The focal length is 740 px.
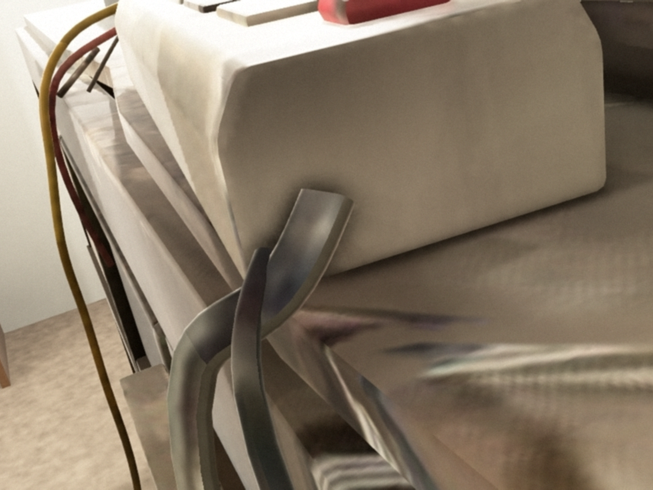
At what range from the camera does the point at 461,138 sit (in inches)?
5.97

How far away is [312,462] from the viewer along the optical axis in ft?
0.435

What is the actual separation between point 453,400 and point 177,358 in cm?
5.3

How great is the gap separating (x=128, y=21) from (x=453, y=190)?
0.221 m

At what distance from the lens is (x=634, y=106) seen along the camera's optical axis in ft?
0.728

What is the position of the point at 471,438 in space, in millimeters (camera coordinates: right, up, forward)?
(20, -27, 103)

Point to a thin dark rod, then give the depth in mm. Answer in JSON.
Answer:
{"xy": [92, 54], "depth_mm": 546}

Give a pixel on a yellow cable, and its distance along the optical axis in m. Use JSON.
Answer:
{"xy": [106, 388], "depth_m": 0.472}

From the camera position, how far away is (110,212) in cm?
43.3

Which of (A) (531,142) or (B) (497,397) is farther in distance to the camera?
(A) (531,142)

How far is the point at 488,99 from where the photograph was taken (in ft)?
0.493

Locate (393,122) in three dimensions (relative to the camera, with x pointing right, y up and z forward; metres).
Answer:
(0.013, 0.024, 0.145)

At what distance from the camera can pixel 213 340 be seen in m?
0.132

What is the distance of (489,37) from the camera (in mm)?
146

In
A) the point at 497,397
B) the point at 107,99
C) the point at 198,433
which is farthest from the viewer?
the point at 107,99

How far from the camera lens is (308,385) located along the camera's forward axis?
5.98 inches

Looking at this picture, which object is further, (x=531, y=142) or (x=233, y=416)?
(x=233, y=416)

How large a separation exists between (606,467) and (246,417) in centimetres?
5.4

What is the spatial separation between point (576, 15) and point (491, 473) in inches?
3.85
